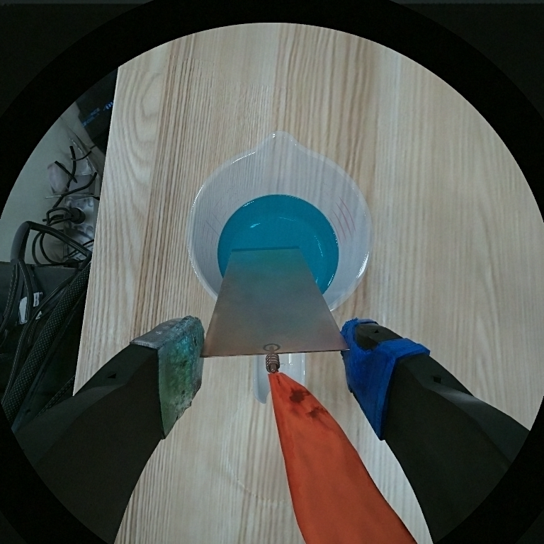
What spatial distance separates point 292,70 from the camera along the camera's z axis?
1.020 ft

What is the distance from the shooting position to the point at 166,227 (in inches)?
11.47

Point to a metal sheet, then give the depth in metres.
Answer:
[272,314], 0.145 metres

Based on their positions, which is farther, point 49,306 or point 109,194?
point 49,306

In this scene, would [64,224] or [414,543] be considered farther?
[64,224]

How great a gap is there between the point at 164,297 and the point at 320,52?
8.89 inches

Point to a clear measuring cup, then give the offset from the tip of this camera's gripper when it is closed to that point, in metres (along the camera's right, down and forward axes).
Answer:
(336, 237), offset (0.041, -0.037, 0.120)

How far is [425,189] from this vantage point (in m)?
0.30

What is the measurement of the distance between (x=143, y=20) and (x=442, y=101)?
345 millimetres

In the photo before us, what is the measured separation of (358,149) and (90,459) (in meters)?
0.28

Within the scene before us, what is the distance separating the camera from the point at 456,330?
280 mm

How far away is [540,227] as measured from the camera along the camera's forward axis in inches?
11.50

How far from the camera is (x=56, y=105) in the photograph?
0.59 inches

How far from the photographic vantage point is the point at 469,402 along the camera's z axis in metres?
0.08

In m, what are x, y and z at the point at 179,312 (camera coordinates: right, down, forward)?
(-0.066, 0.028, 0.282)

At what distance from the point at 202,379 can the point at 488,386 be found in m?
0.20

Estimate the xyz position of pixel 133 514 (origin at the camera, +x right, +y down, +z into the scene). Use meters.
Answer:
(-0.091, 0.160, 0.262)

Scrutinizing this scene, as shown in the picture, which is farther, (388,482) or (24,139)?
(388,482)

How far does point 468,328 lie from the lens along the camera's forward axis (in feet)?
0.92
